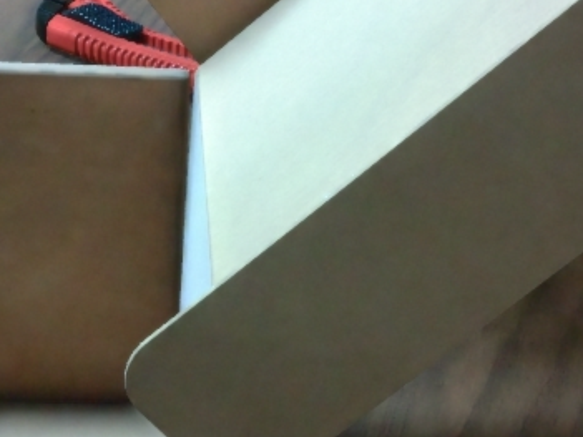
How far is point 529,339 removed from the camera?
1.985 ft

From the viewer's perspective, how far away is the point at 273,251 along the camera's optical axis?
0.318m

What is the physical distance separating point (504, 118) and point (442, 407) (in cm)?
26.5

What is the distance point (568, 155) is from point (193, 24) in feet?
0.693

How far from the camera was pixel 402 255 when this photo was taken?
1.057ft

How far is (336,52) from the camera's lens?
458 mm

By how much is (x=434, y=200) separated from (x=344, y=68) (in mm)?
134

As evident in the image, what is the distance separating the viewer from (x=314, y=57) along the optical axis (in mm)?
465

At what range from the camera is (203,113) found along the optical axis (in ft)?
1.609

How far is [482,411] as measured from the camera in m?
0.567

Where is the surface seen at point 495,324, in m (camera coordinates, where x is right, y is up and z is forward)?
(0.062, -0.032, 0.612)

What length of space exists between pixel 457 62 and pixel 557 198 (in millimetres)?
92

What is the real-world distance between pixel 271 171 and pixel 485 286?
11.5 cm

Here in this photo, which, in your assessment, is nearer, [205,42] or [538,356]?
[205,42]

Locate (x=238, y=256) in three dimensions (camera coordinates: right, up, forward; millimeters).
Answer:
(-11, -8, 416)

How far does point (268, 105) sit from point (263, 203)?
0.144 ft

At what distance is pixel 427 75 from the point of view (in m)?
0.414

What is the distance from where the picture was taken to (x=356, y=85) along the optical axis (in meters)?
0.436

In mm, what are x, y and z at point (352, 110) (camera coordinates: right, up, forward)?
(13, 23, 428)
